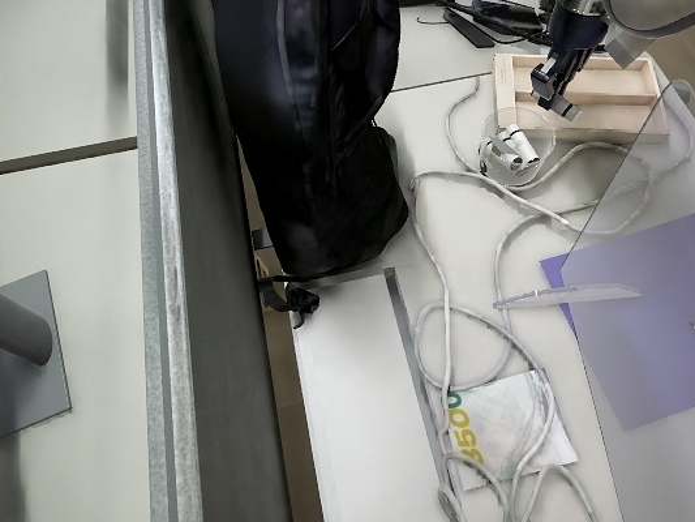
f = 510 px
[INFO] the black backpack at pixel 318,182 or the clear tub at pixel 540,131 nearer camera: black backpack
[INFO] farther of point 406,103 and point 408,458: point 406,103
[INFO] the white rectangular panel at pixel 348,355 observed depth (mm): 731
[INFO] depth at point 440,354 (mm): 728
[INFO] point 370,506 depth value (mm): 642
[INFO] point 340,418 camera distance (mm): 692
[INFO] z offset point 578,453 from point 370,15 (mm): 156
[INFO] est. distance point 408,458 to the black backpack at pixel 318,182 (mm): 375
